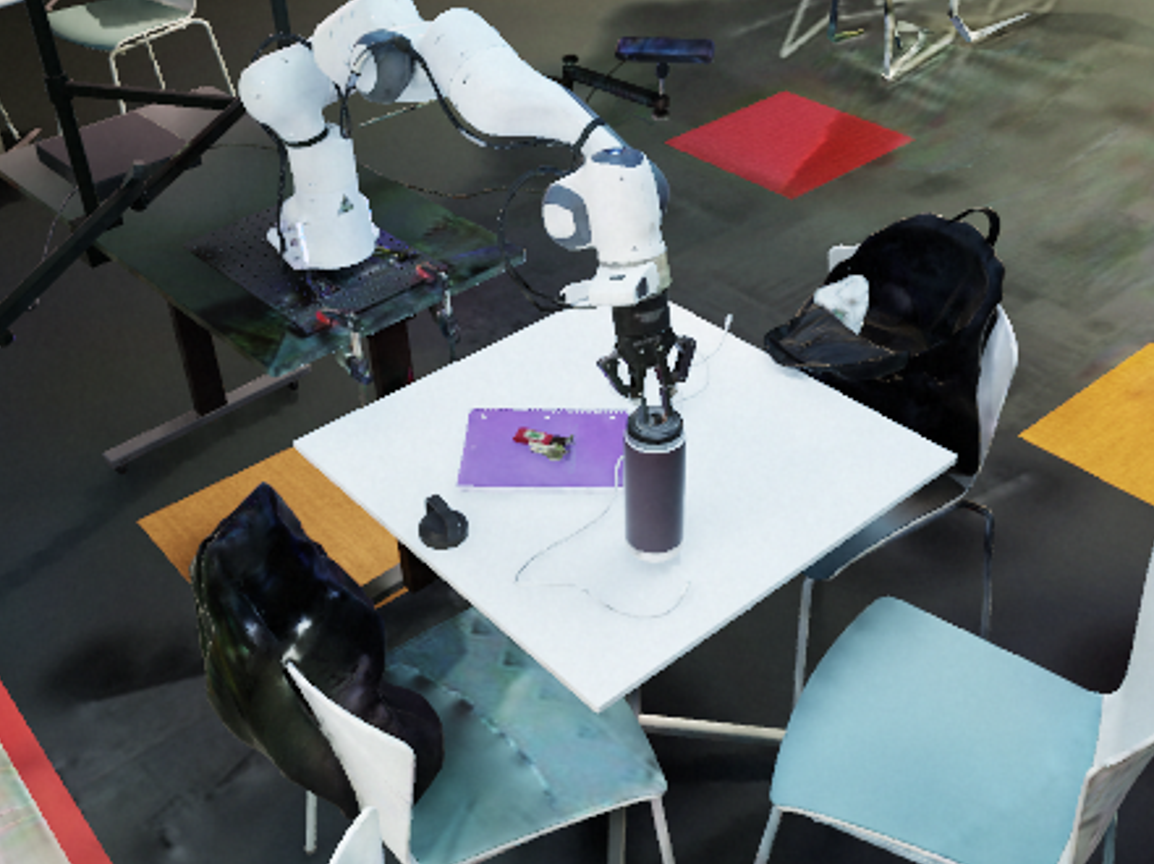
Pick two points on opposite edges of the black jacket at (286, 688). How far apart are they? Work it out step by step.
Actual size ≈ 24.2 cm
Endpoints: (234, 735), (375, 610)
Size in the image = √((375 - 234)² + (735 - 610)²) = 188 px
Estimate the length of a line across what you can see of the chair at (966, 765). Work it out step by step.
Actual size ≈ 47.7 cm
Endpoints: (792, 710), (1117, 814)
Size in the image = √((1117 - 792)² + (814 - 710)²) = 341 px
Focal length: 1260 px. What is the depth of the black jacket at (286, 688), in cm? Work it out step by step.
Distance from the camera = focal length × actual size / size in the image = 1260 × 24.2 / 188 = 162.2 cm
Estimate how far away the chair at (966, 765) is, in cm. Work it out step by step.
Distance from the camera = focal length × actual size / size in the image = 1260 × 47.7 / 341 = 176.3 cm
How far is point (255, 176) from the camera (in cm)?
269.1
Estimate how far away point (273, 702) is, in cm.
159.0
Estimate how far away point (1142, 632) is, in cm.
181.1
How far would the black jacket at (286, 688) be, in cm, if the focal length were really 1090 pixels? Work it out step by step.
Distance from the camera = focal length × actual size / size in the image = 1090 × 24.2 / 188 = 140.3 cm
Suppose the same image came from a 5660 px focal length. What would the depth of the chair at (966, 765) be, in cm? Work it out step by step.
Distance from the camera = focal length × actual size / size in the image = 5660 × 47.7 / 341 = 791.7 cm
